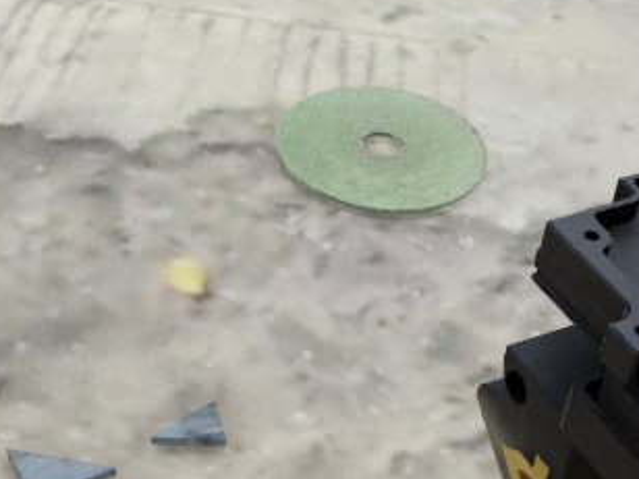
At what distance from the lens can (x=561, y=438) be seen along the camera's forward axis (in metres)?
0.176

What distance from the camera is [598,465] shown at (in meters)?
0.160

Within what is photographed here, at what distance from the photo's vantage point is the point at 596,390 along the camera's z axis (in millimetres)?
166

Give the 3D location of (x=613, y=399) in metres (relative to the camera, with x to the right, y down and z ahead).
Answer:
(0.040, 0.022, 0.156)

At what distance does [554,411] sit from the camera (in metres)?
0.176

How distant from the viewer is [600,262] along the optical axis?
16.4cm

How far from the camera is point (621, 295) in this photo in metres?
0.159

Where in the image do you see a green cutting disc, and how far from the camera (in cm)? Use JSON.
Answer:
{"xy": [438, 154], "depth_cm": 44.3}

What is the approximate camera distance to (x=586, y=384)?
16.3cm

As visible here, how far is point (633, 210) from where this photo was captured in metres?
0.178
